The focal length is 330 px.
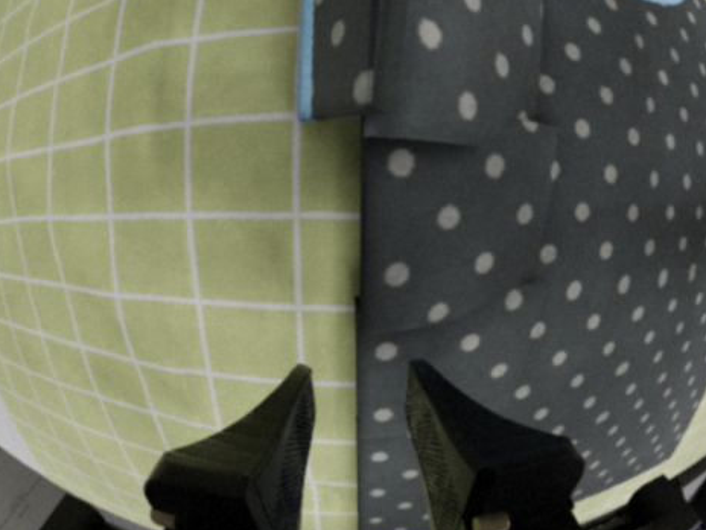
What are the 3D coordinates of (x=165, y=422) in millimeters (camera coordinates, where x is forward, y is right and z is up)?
(159, -113, -95)

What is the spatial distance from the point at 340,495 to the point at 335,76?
0.711 ft

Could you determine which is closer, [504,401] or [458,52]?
[458,52]

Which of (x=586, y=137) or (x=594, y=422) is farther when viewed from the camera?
(x=594, y=422)

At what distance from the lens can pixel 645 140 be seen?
10.7 centimetres

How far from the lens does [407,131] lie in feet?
0.257

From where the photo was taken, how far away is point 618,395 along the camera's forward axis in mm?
145

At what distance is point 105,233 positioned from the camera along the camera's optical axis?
0.128 metres

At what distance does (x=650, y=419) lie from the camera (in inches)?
6.07

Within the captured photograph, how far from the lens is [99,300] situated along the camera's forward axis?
0.437ft

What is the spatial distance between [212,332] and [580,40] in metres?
0.217

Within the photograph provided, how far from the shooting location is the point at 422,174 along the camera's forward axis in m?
0.095

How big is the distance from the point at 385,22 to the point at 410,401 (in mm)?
113

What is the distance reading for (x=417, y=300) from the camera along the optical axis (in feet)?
0.368

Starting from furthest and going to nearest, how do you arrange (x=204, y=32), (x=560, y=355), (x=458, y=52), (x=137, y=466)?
(x=137, y=466) > (x=560, y=355) > (x=204, y=32) > (x=458, y=52)

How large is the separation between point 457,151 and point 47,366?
281 millimetres

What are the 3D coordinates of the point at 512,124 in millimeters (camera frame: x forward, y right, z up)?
(99, 56, 50)

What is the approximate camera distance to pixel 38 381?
0.159 meters

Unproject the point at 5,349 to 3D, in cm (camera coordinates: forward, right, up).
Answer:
(15.4, -28.9, -7.3)

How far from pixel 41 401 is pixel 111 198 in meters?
0.207

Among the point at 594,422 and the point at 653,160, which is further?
the point at 594,422

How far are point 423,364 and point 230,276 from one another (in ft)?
0.282

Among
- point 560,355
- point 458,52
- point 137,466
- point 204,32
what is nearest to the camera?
point 458,52
